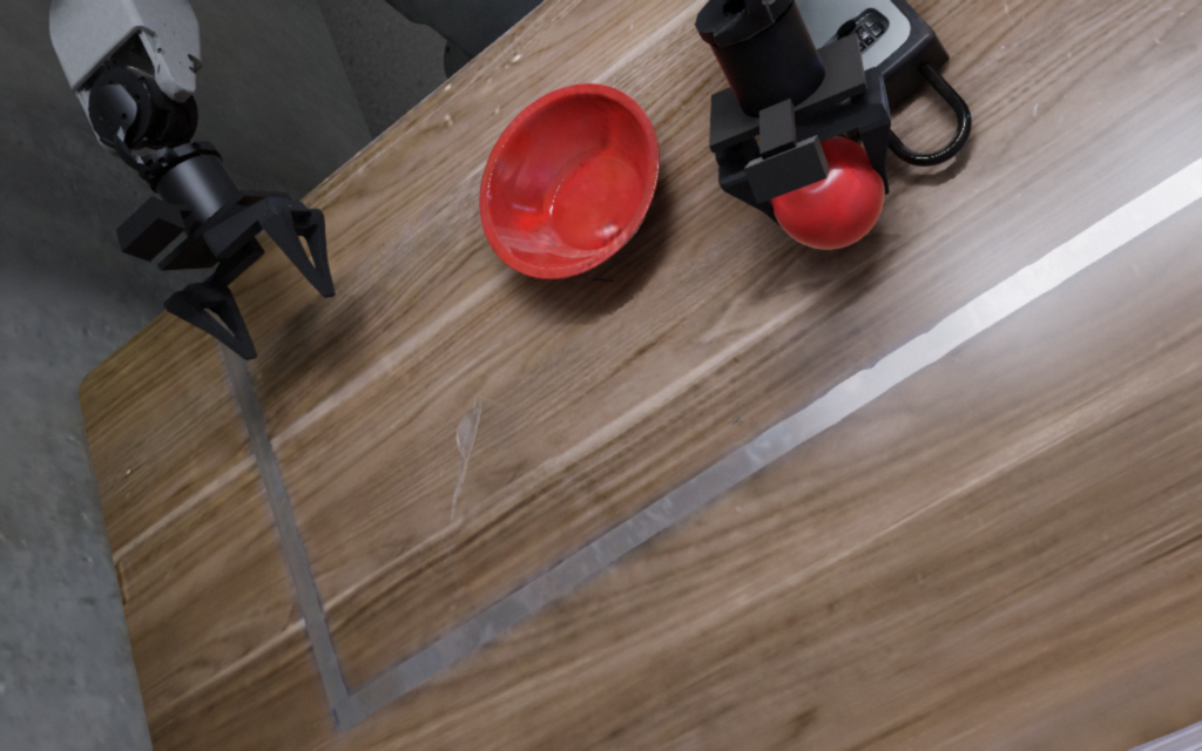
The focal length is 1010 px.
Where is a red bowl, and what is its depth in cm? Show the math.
Position in the image: (556, 203)
Opposite edges: (523, 274), (616, 88)
Span in pixels = sqrt((616 - 523)^2 + (274 - 88)^2) = 208 px
Real span: about 16.5 cm
Distance from the camera = focal length * real span / span in pixels = 1010 * 16.5 / 208 = 80.1 cm
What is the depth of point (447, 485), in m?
0.860
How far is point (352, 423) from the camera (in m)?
0.924
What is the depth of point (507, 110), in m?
0.915
